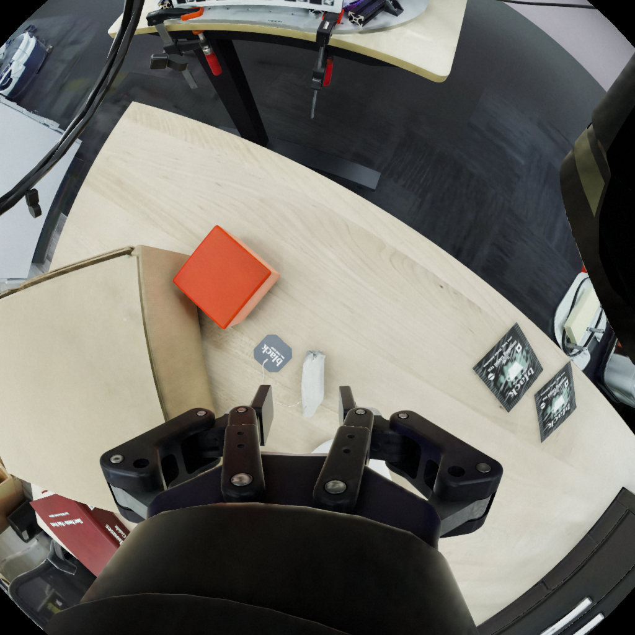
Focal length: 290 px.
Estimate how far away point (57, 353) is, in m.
0.153
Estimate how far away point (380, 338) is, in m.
0.237
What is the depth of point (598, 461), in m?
0.261
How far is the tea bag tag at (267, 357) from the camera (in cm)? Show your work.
True span ≈ 2.8 cm
Opposite edges: (256, 346), (279, 370)
Span in pixels = √((279 − 256)² + (370 − 346)²) = 33 px
Distance = focal length × true span ÷ span in pixels = 290 × 2.8 ÷ 33 = 24.6 cm
